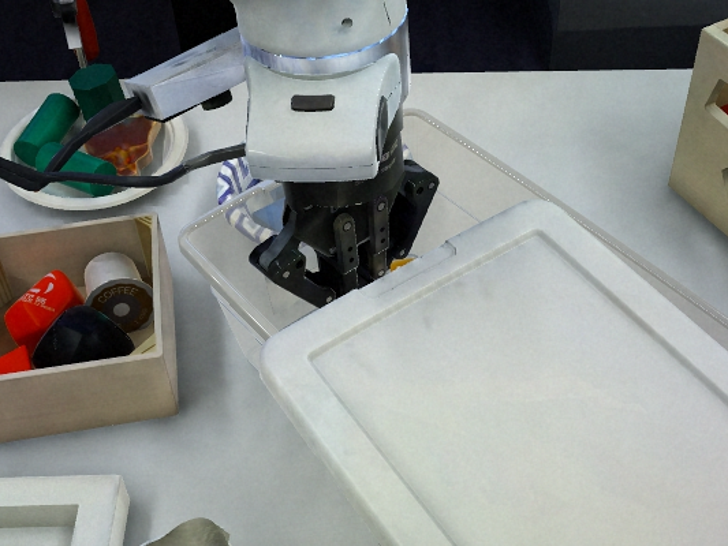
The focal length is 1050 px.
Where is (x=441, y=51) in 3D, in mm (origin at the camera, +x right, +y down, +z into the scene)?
(168, -479, 2272)

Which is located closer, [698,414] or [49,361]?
[698,414]

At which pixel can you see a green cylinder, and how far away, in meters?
(28,146), 0.842 meters

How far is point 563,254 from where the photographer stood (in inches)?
23.35

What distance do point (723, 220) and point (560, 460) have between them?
1.133 feet

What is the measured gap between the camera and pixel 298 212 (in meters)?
0.60

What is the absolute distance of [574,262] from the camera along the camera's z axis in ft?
1.93

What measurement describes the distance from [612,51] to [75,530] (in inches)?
71.14

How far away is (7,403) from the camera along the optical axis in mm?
649

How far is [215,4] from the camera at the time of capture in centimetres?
102.2

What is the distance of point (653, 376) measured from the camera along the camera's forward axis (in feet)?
1.76

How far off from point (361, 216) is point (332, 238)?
23 millimetres

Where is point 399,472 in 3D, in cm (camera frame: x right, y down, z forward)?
(1.7, 9.6, 50.8)

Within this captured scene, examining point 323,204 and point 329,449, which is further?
point 323,204

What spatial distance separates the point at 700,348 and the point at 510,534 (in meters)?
0.15

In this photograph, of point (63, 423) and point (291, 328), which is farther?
point (63, 423)

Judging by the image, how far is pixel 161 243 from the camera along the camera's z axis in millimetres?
732

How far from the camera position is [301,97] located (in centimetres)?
51.3
